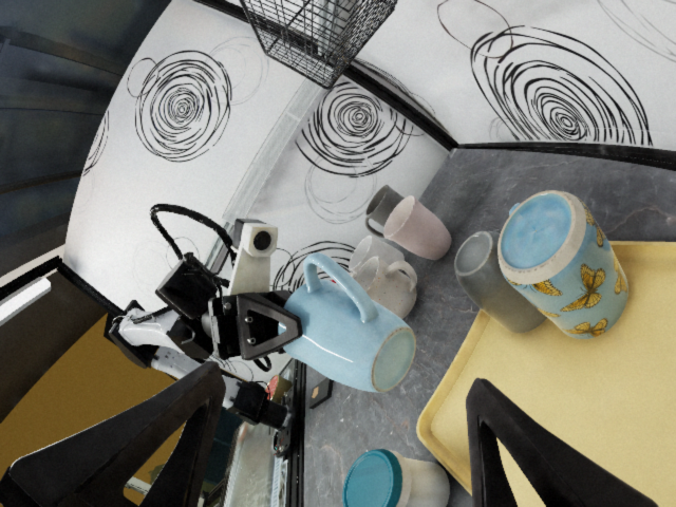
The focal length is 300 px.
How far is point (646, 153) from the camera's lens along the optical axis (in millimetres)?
203

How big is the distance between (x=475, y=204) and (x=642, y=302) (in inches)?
14.00

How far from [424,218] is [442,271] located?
0.315ft

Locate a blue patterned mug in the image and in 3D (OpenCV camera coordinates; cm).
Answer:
(574,259), at (14.9, 0.4, 14.8)

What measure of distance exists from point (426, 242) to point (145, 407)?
46.0 cm

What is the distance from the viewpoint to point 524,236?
193 mm

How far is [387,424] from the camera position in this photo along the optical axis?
0.379 metres

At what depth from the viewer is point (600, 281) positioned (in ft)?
0.503

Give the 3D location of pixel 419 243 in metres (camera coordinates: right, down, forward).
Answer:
(0.133, -0.016, 0.475)

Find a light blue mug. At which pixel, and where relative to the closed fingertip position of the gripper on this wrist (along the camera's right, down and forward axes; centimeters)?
[371, 336], offset (2.2, 1.2, 11.2)

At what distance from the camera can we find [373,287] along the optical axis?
0.465 m

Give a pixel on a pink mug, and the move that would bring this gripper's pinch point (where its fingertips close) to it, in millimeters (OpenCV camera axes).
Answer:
(415, 225), offset (121, -92, 364)

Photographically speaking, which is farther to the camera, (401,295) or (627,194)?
(401,295)

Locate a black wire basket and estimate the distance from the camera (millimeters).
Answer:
[257,35], 231 millimeters

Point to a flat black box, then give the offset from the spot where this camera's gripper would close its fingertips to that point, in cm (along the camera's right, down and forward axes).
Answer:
(321, 394), offset (-3.7, 25.3, 49.2)

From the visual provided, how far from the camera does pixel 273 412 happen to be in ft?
1.979

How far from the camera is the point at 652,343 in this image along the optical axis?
131 millimetres

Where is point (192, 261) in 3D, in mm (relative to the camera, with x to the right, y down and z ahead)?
(-162, 9, 306)

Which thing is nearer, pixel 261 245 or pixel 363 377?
pixel 363 377

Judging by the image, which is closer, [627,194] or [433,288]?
[627,194]

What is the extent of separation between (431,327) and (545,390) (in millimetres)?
224

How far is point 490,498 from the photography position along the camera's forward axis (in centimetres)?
6.5

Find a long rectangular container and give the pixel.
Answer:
[255, 187]
